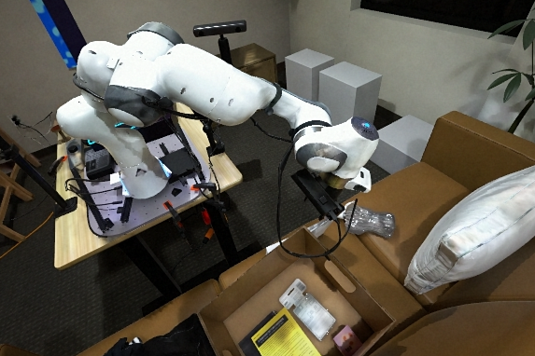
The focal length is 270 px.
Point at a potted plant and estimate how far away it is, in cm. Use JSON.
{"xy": [530, 32], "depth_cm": 110.3}
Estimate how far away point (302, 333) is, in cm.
82.7
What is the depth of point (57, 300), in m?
1.560
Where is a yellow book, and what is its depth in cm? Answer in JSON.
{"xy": [288, 351], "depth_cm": 80.5}
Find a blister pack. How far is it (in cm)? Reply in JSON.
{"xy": [308, 302], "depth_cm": 89.3}
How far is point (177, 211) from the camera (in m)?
0.964
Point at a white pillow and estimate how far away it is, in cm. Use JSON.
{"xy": [470, 254], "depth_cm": 65.1}
